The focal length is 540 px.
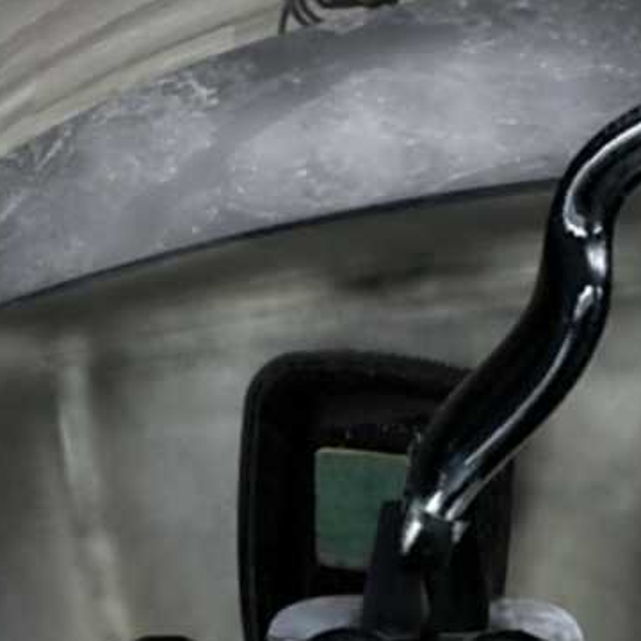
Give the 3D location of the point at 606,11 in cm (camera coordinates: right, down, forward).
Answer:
(10.0, -12.0, 16.1)

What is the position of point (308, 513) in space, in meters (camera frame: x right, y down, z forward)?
(-0.010, 0.125, 0.338)

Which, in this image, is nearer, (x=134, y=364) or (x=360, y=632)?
(x=360, y=632)

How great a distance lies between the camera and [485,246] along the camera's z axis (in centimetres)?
29.2

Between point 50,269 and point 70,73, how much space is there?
1638 millimetres

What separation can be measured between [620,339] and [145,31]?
159.5 centimetres

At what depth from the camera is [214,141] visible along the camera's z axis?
0.213 meters

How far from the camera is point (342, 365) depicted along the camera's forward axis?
285 mm

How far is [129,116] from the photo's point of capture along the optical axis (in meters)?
0.233

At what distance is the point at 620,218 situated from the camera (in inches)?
9.98

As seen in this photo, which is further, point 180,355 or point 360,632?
point 180,355

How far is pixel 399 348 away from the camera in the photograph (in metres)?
0.326

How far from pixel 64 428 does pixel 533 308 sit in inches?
16.65

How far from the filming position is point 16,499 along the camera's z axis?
35.5 centimetres

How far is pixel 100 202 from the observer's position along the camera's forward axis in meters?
0.234

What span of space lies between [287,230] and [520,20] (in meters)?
0.120

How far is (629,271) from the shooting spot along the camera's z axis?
27.6cm

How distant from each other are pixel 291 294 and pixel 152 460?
166 millimetres

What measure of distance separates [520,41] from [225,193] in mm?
125

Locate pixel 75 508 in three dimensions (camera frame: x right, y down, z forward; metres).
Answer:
(-0.205, 0.144, 0.396)
